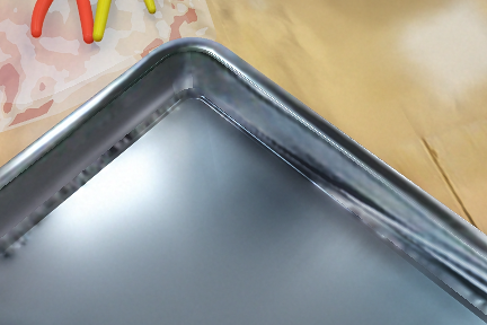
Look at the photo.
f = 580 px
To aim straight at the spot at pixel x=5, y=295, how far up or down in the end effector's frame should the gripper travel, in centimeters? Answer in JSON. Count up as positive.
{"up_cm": -18.2}

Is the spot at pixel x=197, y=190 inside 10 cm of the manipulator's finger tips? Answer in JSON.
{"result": false}

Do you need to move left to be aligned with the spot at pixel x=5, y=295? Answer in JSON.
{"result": true}

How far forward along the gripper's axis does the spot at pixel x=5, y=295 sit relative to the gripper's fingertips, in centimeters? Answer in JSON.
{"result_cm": 22.3}

